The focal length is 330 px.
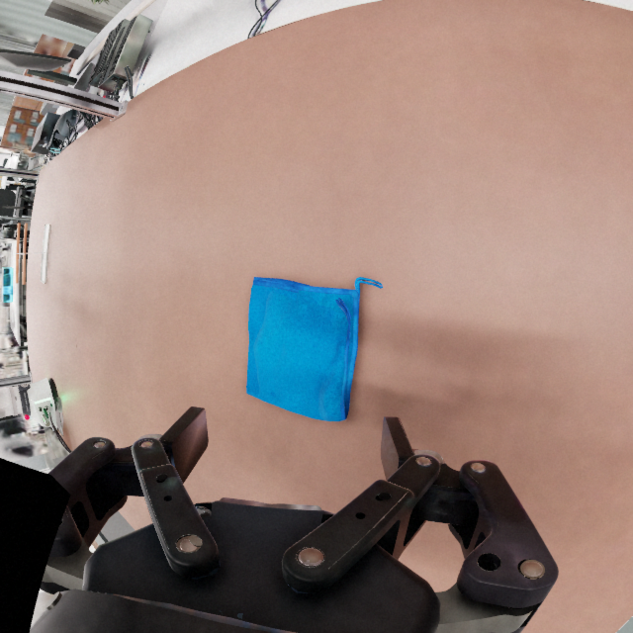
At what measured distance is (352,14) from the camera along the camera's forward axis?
0.306m

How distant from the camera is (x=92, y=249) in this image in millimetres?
696

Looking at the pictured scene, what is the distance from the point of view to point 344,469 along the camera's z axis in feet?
1.175

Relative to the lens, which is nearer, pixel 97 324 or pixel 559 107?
pixel 559 107

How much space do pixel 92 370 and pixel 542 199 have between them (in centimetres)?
98.6

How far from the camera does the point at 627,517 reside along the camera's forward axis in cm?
18.5

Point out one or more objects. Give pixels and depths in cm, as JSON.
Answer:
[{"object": "blue towel", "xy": [320, 335], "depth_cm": 35.3}, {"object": "long white strip", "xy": [44, 259], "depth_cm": 101.8}]

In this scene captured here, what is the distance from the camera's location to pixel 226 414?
45.4cm

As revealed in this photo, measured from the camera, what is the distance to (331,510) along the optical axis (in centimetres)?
37.1

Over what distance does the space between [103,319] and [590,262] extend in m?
0.879

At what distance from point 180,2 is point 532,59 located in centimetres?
90.1

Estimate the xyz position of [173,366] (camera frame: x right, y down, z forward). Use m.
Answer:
(-0.242, 0.085, 0.514)

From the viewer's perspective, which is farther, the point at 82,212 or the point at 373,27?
the point at 82,212

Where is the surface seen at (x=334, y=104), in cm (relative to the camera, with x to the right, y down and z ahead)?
(2.2, -25.5, 33.5)

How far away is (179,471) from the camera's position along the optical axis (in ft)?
0.370

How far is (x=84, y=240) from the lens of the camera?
730 millimetres

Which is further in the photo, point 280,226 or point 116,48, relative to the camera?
point 116,48

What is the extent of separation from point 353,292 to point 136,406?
1.781 ft
